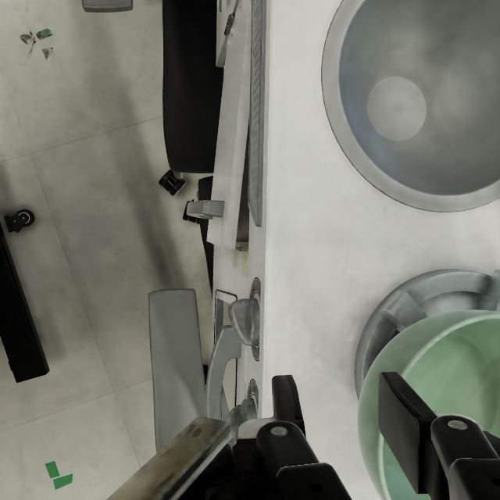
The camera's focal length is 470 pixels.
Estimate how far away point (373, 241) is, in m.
0.294
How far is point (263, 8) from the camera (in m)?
0.304
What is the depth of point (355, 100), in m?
0.350
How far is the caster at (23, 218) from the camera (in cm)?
100.3
